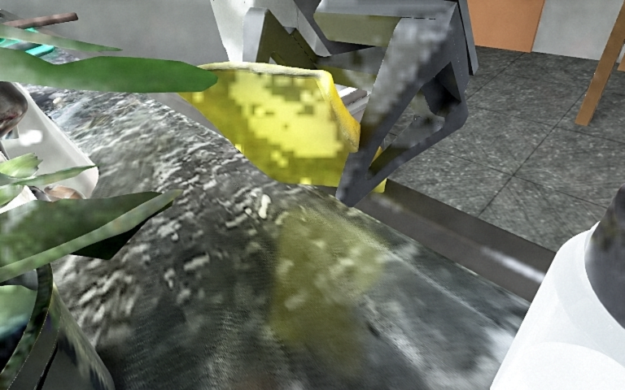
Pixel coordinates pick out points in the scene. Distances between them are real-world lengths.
1. Please compute the straight-line distance between the point at <35, 47> and the point at <8, 340>.
about 78.6 centimeters
2. Need to know if the point at <37, 74> is further from the camera than the point at <8, 340>. (Y/N)
N
3. I want to know how far the point at <6, 331> is from the camera.
about 11.6 centimeters
